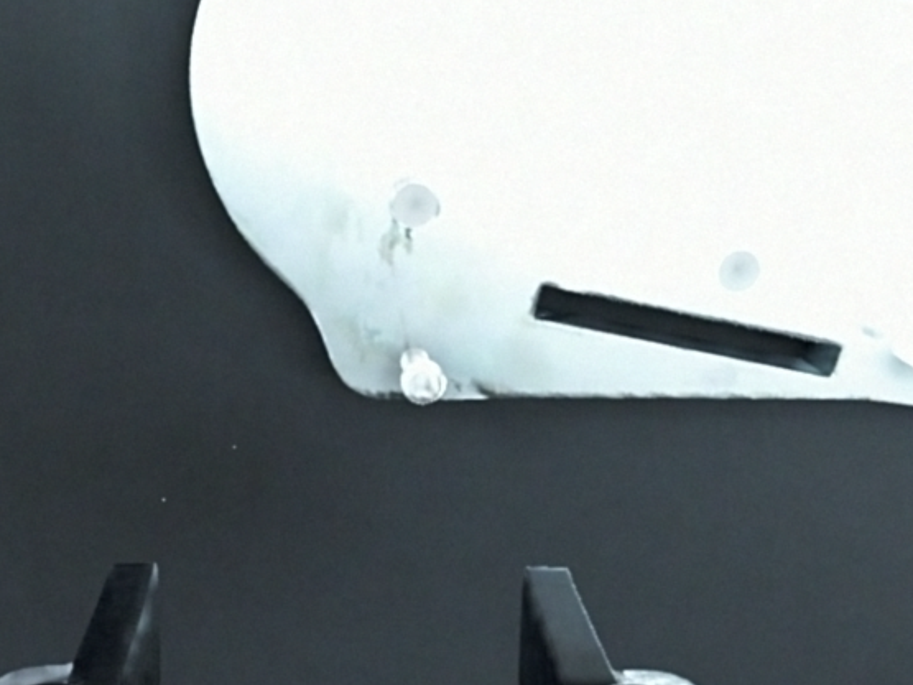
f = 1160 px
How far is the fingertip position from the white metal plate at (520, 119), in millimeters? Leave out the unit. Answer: 182
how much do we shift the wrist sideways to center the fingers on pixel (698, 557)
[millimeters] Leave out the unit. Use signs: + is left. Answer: -125
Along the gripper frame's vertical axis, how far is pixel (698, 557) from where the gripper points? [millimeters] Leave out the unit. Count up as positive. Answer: -82
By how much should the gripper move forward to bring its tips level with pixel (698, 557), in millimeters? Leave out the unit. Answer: 188
